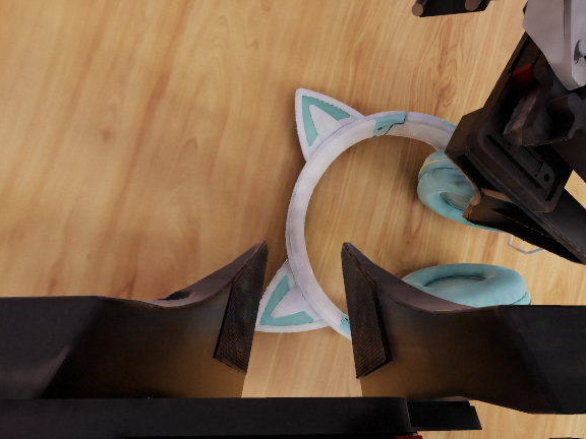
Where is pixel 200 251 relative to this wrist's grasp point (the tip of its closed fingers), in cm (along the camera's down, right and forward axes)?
(1.3, -7.4, 4.7)

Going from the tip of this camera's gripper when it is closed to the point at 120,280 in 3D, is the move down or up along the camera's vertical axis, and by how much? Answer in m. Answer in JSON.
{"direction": "down", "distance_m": 0.032}

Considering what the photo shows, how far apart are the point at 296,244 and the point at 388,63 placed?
18.0 cm

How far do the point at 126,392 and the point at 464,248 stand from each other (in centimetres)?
26.7

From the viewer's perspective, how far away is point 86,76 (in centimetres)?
17.7

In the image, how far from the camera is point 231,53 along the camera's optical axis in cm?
18.9

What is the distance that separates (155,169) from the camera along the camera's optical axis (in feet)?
0.602

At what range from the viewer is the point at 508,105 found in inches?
3.34

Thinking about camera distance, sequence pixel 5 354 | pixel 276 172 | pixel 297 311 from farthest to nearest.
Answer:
pixel 276 172, pixel 297 311, pixel 5 354

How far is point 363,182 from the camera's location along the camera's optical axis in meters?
0.206

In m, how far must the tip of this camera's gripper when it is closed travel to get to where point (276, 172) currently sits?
0.074

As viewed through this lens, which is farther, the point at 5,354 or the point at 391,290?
the point at 391,290

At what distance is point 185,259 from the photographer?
0.615 feet

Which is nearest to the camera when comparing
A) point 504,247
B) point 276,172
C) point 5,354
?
point 5,354

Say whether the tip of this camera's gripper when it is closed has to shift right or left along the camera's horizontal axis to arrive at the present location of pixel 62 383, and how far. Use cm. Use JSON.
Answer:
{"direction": "left", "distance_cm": 3.4}

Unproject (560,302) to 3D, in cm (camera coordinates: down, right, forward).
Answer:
(9.4, 30.2, 24.1)

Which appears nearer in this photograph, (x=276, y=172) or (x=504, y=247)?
(x=276, y=172)

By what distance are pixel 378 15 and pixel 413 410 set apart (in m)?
0.273

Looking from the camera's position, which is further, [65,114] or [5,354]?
[65,114]

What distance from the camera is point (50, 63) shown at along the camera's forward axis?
0.174 metres

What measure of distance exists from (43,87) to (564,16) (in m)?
0.261

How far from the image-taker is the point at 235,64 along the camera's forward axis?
0.622 feet

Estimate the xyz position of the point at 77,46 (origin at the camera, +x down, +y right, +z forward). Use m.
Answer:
(-0.114, -0.138, 0.176)

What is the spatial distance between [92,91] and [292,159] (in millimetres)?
140

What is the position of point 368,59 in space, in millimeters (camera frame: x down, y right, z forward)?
(-138, 68, 204)

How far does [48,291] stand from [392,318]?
21.6 centimetres

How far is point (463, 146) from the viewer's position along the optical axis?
0.087 metres
